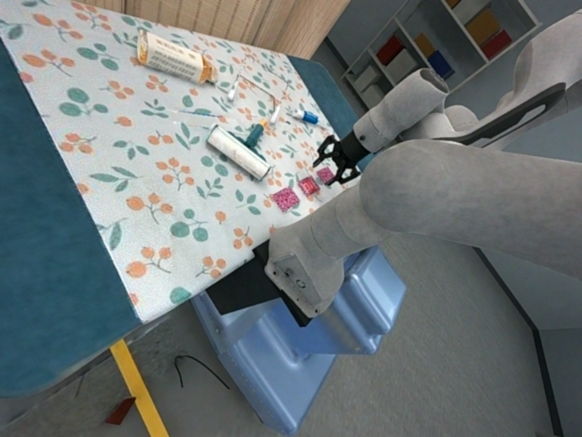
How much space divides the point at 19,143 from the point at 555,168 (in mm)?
693

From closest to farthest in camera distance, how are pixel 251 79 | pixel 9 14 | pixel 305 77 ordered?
pixel 9 14 < pixel 251 79 < pixel 305 77

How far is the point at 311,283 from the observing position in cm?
46.5

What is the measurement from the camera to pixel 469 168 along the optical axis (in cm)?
22.1

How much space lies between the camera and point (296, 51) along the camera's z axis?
1.649m

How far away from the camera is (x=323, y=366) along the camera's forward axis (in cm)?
98.2

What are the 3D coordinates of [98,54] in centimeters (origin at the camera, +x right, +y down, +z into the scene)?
(-42.0, -35.9, 49.5)

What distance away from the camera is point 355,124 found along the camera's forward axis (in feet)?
1.779

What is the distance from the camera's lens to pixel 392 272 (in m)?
0.741

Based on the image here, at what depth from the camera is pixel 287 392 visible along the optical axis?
0.851m

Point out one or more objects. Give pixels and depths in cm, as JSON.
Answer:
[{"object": "pink card", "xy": [288, 195], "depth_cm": 65.1}, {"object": "amber drink bottle", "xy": [183, 66], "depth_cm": 57.8}, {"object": "reddish-brown box", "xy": [116, 414], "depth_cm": 76.5}, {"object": "bent metal wires", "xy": [275, 115], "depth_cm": 73.5}]

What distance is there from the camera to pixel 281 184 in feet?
2.159

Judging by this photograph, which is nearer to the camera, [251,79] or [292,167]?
[292,167]

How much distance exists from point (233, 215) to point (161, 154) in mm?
198

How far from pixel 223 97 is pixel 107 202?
1.483 feet

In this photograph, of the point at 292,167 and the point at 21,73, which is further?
the point at 292,167

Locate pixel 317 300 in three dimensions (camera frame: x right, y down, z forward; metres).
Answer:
(0.057, 0.174, 0.483)

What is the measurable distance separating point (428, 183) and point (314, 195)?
51.5 centimetres
